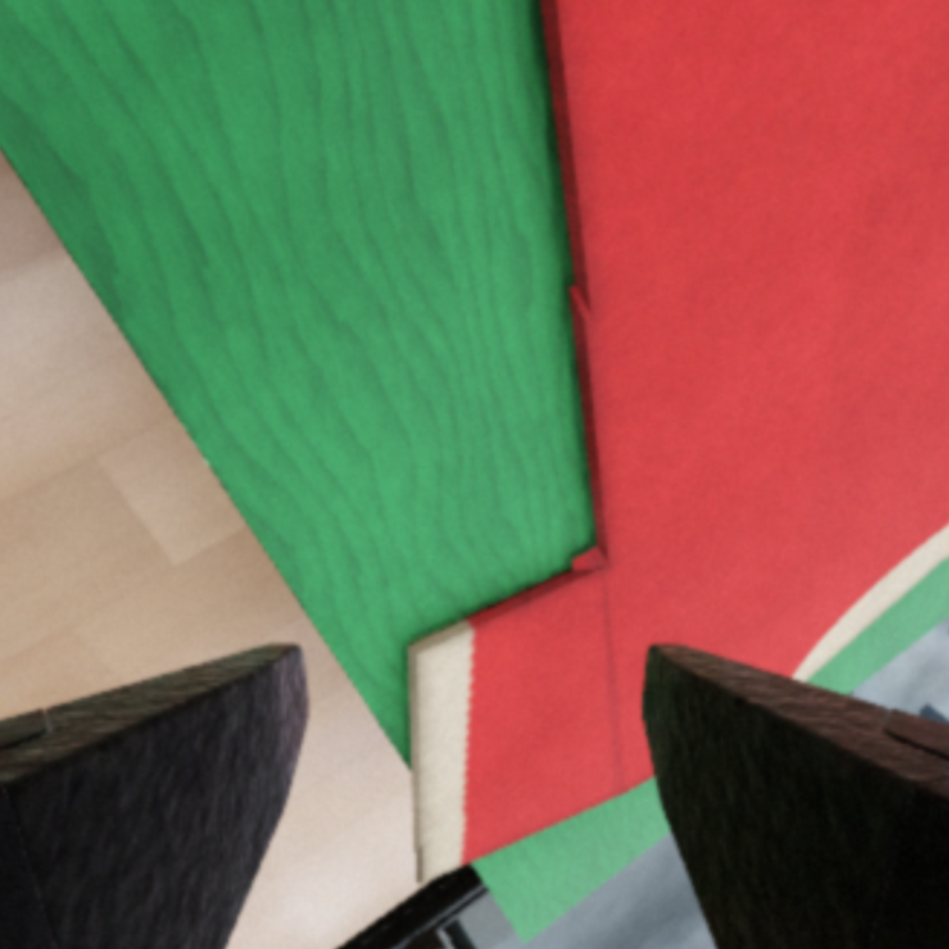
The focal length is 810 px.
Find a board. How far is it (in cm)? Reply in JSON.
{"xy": [371, 392], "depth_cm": 13.4}
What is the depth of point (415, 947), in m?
0.45
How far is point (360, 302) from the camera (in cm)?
12.4
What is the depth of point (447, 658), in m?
0.18
